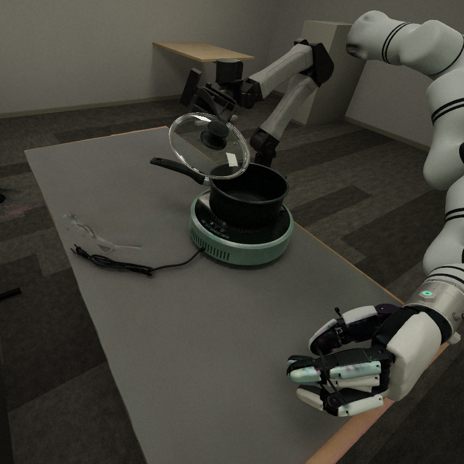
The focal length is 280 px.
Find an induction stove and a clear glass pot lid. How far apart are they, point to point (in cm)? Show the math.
Induction stove: pixel (233, 251), depth ≈ 62.0 cm
Clear glass pot lid: pixel (215, 147), depth ≈ 60.5 cm
Offset in the image plane ≈ 23.0 cm
Depth offset = 62.0 − 60.5 = 1.5 cm
Distance = √(offset in the image plane² + depth offset²) = √(23.0² + 1.5²) = 23.0 cm
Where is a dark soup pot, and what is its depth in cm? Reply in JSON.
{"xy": [245, 205], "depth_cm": 60.6}
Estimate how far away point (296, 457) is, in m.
0.40
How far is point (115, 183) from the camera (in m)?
0.91
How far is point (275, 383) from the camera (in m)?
0.47
